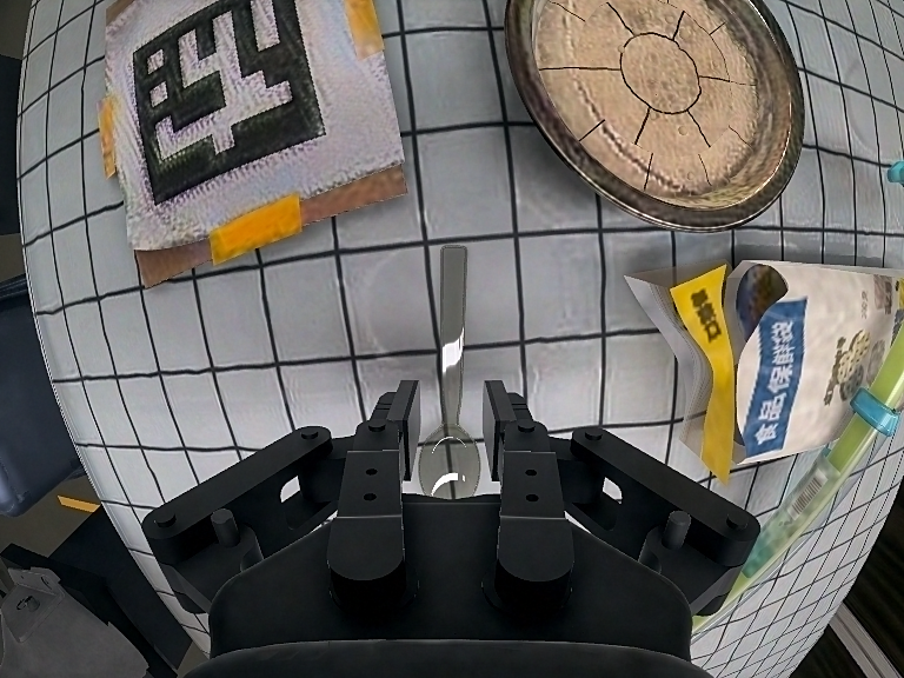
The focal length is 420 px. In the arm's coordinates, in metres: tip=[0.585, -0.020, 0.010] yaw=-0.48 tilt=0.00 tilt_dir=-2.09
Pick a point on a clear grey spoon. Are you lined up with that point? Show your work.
Clear grey spoon: pixel (441, 459)
Where the gripper would land: (451, 383)
Gap right in the picture ≈ -0.005 m
Gap up in the picture ≈ -0.043 m
Picture right, in the arm's axes = (cos(yaw), sin(yaw)) = (cos(-0.48), sin(-0.48)) = (0.887, -0.462)
Picture up, in the arm's axes = (-sin(yaw), cos(yaw)) = (0.462, 0.887)
Move = gap right × picture right + gap up × picture up = -0.005 × (0.887, -0.462) + (-0.043) × (0.462, 0.887) = (-0.024, -0.036) m
New position = tip + move = (0.585, -0.020) + (-0.024, -0.036) = (0.561, -0.056) m
Distance to move = √((-0.024)² + (-0.036)²) = 0.043 m
Lined up (within 0.02 m)? 0.043 ≥ 0.02, so no
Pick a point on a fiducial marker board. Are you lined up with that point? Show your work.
Fiducial marker board: pixel (207, 181)
Where the gripper would land: (451, 383)
Gap right in the picture ≈ -0.112 m
Gap up in the picture ≈ 0.093 m
Picture right, in the arm's axes = (cos(yaw), sin(yaw)) = (cos(-0.48), sin(-0.48)) = (0.887, -0.462)
Picture up, in the arm's axes = (-sin(yaw), cos(yaw)) = (0.462, 0.887)
Move = gap right × picture right + gap up × picture up = -0.112 × (0.887, -0.462) + 0.093 × (0.462, 0.887) = (-0.056, 0.134) m
New position = tip + move = (0.585, -0.020) + (-0.056, 0.134) = (0.529, 0.114) m
Distance to move = √((-0.056)² + 0.134²) = 0.145 m
Lined up (within 0.02 m)? 0.145 ≥ 0.02, so no
